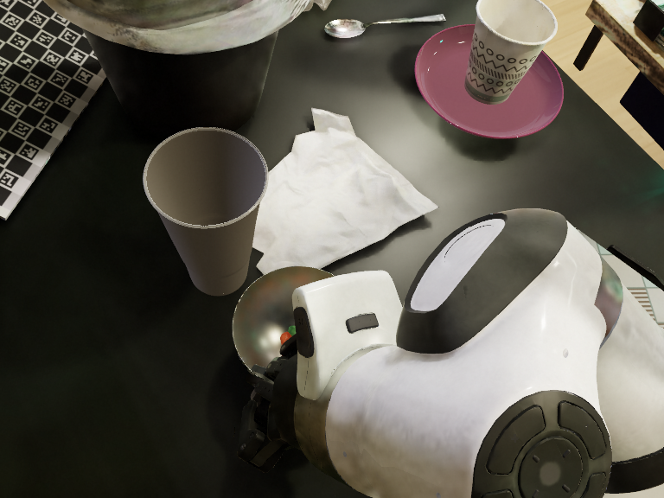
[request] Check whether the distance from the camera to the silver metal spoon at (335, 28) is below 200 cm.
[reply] Yes.
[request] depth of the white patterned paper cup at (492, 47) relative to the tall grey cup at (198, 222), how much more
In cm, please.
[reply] 10.1 cm.
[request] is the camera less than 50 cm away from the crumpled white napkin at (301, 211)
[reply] No.
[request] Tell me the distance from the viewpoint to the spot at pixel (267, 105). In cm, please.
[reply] 81.8 cm.
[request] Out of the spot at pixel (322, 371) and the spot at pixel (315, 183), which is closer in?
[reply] The spot at pixel (322, 371).
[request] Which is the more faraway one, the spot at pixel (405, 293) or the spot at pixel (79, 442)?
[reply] The spot at pixel (405, 293).
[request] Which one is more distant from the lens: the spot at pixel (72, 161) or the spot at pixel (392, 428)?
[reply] The spot at pixel (72, 161).
